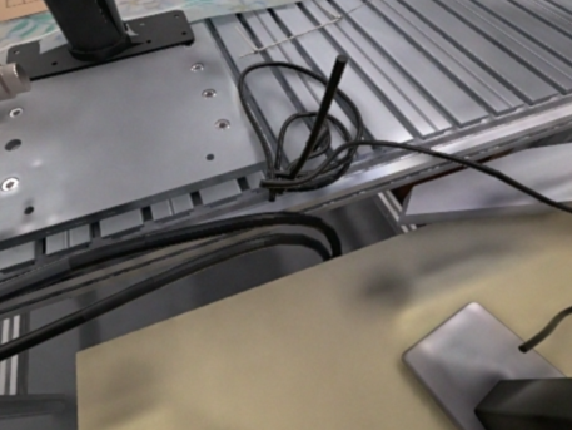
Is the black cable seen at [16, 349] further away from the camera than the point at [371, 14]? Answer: Nope.
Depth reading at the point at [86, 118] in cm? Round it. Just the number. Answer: 25
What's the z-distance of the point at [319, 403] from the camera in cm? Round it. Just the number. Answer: 22
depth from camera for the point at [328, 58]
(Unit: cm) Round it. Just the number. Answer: 33
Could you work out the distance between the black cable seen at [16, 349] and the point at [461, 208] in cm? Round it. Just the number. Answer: 36
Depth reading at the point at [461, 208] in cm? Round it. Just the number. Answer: 29
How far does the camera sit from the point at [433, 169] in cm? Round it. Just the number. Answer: 30
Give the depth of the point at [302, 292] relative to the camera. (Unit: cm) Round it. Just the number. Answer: 26
